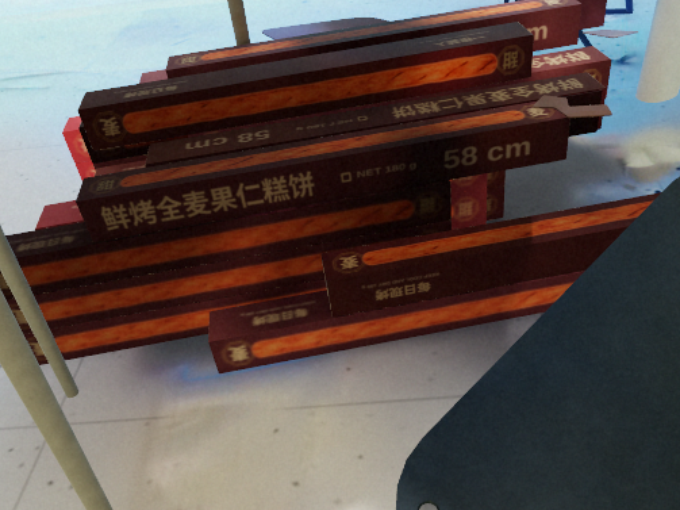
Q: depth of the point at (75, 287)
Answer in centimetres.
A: 82.8 centimetres
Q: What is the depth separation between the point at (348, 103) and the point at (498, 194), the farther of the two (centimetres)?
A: 13.2 centimetres
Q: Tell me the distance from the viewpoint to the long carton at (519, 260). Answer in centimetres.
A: 80.1 centimetres
